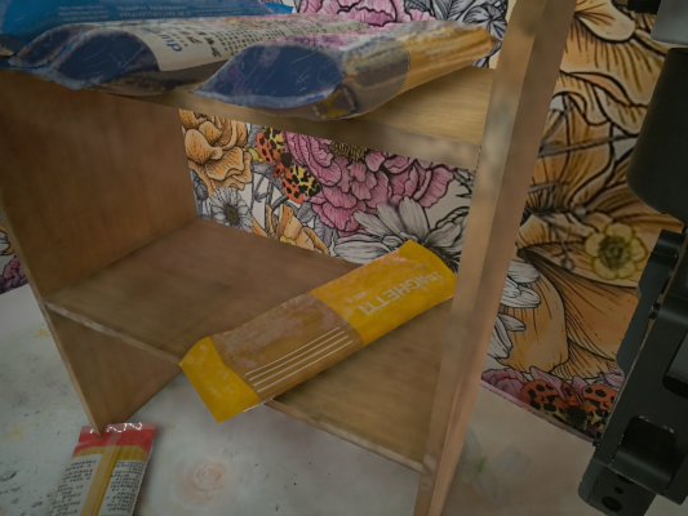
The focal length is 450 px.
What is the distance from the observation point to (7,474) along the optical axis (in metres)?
0.51

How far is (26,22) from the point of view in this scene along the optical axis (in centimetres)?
25.0

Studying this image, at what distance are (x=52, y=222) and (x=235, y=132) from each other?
435 mm

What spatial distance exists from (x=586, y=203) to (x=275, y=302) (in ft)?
1.11

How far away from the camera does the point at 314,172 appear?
0.71 m

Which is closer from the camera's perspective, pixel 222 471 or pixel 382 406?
pixel 382 406

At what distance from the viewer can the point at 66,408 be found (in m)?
0.59

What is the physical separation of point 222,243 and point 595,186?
0.41 meters

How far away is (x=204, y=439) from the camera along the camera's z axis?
54.9cm

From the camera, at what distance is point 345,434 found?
317 millimetres

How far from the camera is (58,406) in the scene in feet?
1.93

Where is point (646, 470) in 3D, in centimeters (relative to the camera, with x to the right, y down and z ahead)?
(8.8, 6.2, 12.6)

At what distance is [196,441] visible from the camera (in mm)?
546

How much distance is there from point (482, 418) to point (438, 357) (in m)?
0.26

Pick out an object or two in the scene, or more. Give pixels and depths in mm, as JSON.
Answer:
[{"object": "yellow pasta bag", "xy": [247, 377], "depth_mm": 330}]

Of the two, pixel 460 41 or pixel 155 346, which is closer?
pixel 460 41

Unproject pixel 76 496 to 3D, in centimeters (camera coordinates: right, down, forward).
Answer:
(-27.0, 24.2, 47.3)
